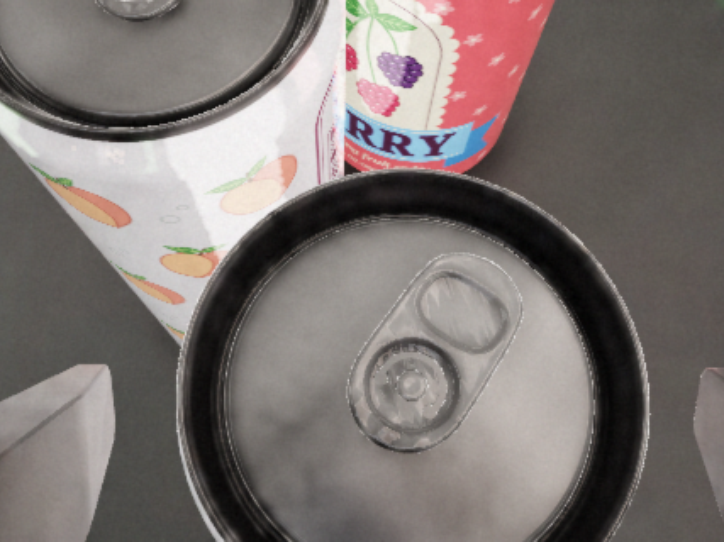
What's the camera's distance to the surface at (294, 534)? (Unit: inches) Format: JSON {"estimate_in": 3.5}
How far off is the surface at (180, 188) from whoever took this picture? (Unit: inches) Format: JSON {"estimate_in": 4.4}
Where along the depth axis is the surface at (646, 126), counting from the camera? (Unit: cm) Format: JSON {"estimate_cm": 27.8}
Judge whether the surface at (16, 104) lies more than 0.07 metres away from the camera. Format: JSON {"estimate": true}
